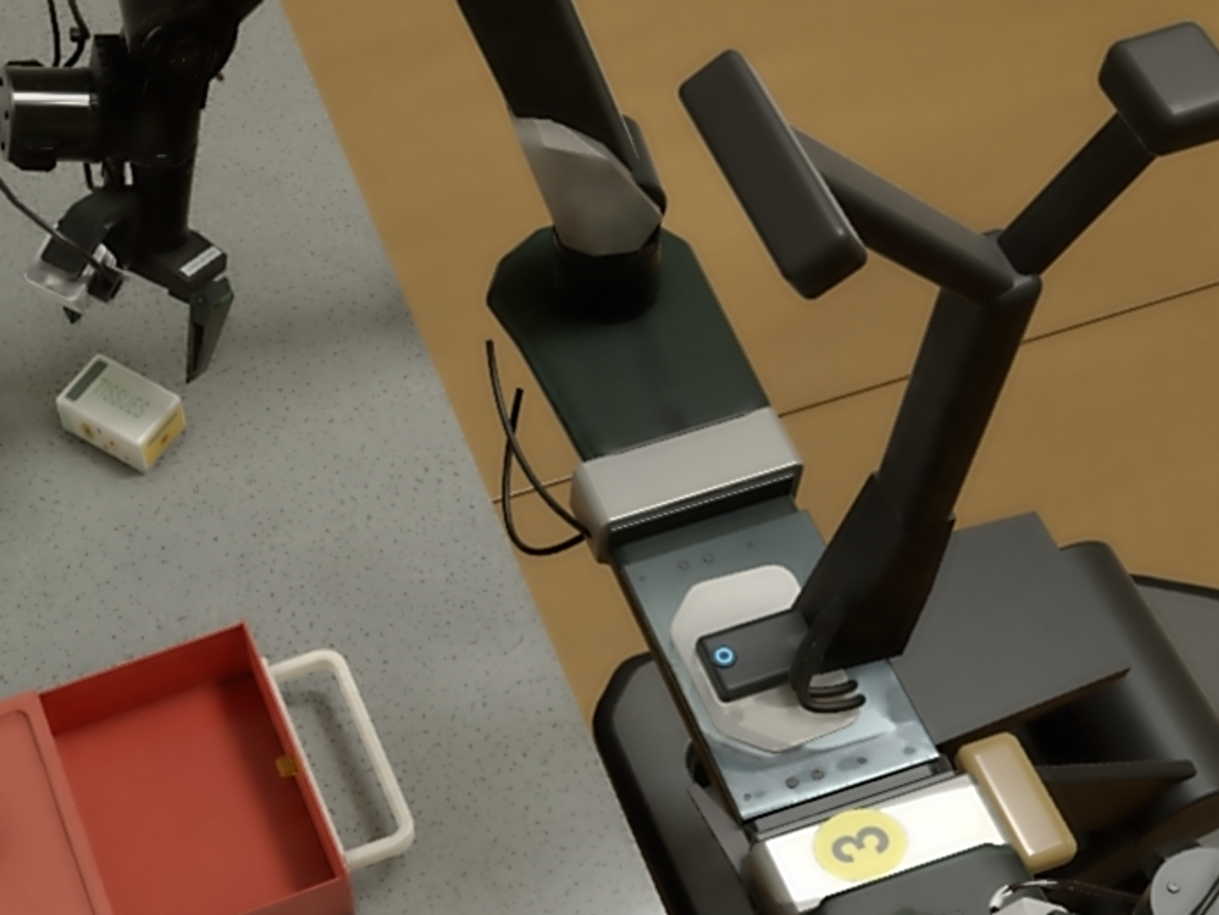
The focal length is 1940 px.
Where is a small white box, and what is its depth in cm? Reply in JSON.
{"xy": [146, 429], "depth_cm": 137.2}
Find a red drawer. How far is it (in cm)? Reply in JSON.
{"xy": [157, 857], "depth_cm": 123.6}
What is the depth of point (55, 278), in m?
1.211
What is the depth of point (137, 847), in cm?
124.0
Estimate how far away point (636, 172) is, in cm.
133.1
